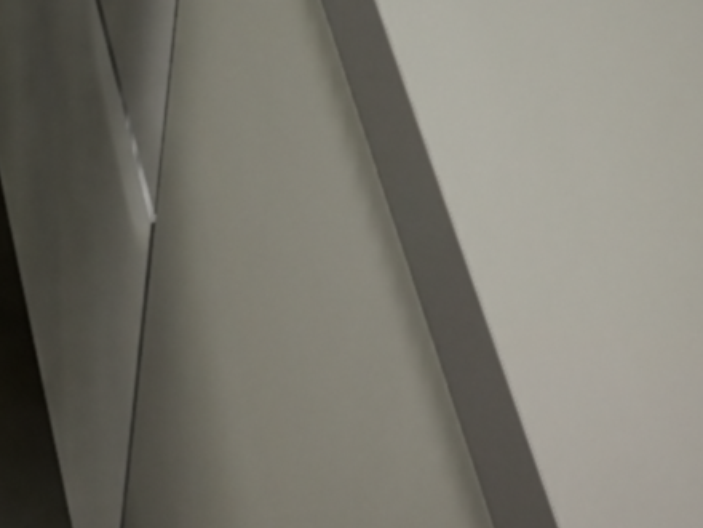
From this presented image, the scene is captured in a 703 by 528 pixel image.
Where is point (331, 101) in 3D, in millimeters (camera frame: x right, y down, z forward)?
(-6, -51, 835)

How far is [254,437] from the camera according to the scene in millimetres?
1004

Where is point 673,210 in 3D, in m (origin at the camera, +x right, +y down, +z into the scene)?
(0.076, -0.013, 0.622)

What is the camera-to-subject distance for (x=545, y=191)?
2.038 ft

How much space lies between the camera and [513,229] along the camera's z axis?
2.008ft

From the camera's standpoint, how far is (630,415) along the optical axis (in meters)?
0.581

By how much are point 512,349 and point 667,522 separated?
5.4cm

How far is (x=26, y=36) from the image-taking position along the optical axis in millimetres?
1505

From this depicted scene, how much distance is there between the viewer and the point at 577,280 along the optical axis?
1.983 ft

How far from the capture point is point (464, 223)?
0.611 m

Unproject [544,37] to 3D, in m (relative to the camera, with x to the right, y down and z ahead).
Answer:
(0.048, -0.056, 0.655)

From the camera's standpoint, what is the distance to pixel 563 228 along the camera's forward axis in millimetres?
614

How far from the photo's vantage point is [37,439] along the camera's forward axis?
1.696 meters
